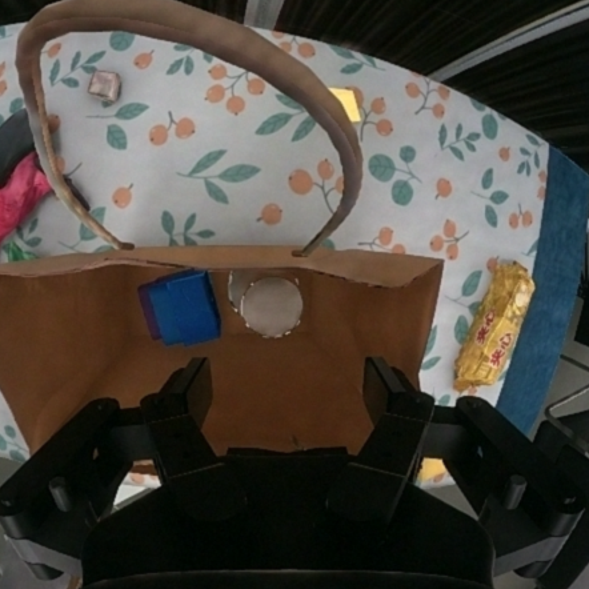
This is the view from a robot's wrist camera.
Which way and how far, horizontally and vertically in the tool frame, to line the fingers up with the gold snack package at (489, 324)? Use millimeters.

You'd move 265 mm to the right and 54 mm down.

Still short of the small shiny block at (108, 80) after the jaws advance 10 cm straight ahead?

Yes

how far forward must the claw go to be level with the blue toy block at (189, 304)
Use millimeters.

About 162 mm.

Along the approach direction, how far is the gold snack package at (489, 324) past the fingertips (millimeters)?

That'd be 256 mm.

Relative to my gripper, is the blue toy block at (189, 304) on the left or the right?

I'd say left.

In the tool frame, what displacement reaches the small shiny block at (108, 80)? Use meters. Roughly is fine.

The hand-frame displacement from the fingertips to the small shiny block at (108, 80) is 0.19 m to the left, 0.23 m up and 0.20 m forward.

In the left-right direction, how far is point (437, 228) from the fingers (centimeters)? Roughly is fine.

My estimate is 19 cm to the right.

